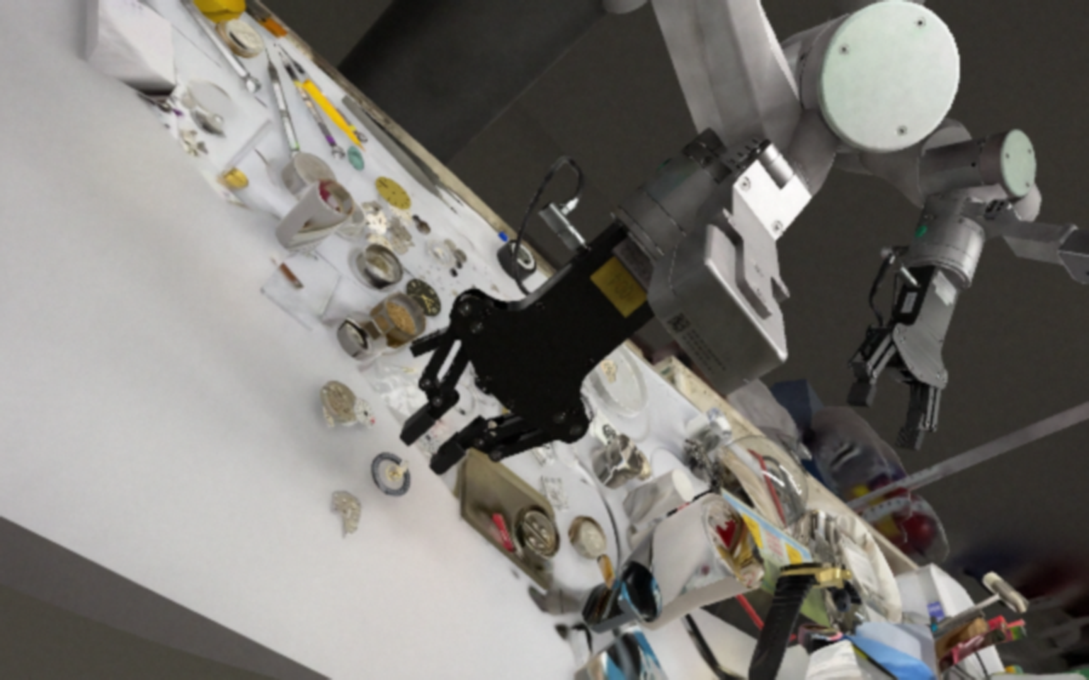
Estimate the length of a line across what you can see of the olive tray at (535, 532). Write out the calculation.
Real span ≈ 7.8 cm
Opposite edges: (461, 471), (556, 554)
Span in the image = √((556 − 461)² + (554 − 471)²) = 126 px
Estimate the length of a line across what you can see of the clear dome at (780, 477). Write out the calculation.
Real span ≈ 7.7 cm
Opposite edges: (753, 435), (802, 509)
Span in the image = √((802 − 753)² + (509 − 435)²) = 89 px
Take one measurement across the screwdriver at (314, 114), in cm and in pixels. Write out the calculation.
Real span ≈ 8.3 cm
Opposite edges: (282, 63), (342, 159)
Span in the image = √((342 − 282)² + (159 − 63)²) = 113 px
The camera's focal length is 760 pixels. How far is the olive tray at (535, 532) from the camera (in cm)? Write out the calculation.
Distance from the camera = focal length × real span / span in the image = 760 × 7.8 / 126 = 47.0 cm
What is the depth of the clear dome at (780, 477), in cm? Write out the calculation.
Distance from the camera = focal length × real span / span in the image = 760 × 7.7 / 89 = 65.8 cm
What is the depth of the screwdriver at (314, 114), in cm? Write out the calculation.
Distance from the camera = focal length × real span / span in the image = 760 × 8.3 / 113 = 55.8 cm
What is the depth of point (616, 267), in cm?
35.2
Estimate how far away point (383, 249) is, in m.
0.500
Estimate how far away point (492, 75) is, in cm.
80.1
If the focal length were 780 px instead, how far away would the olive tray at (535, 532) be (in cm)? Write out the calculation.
Distance from the camera = focal length × real span / span in the image = 780 × 7.8 / 126 = 48.3 cm
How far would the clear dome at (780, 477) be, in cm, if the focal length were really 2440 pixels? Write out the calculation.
Distance from the camera = focal length × real span / span in the image = 2440 × 7.7 / 89 = 211.1 cm
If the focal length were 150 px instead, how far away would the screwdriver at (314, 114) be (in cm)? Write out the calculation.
Distance from the camera = focal length × real span / span in the image = 150 × 8.3 / 113 = 11.0 cm
